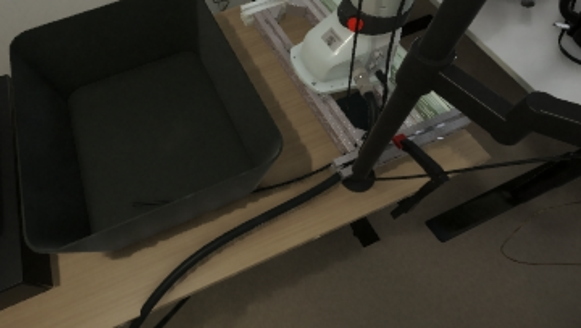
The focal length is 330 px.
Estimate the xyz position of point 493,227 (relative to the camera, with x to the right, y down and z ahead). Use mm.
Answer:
(726, 219, 1445)

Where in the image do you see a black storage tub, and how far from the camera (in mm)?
(81, 165), 603 mm

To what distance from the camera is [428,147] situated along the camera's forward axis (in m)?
0.708

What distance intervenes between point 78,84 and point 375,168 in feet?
2.193

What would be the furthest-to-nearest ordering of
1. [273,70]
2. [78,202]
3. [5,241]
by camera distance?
[273,70], [78,202], [5,241]

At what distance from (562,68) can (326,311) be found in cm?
95.5

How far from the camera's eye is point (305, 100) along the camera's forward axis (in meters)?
0.719

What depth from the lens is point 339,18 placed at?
62.5 centimetres

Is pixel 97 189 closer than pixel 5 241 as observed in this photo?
No

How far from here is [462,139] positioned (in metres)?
0.723

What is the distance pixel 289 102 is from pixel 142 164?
1.102ft

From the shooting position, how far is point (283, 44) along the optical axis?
75.5cm

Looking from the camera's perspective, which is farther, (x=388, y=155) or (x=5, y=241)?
(x=388, y=155)

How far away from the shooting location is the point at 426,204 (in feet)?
4.789

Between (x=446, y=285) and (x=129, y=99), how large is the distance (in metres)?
1.232

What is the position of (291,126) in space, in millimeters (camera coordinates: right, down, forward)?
(-6, -81, 696)

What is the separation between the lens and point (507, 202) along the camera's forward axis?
1.461m

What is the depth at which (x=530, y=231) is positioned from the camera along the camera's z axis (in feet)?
4.758
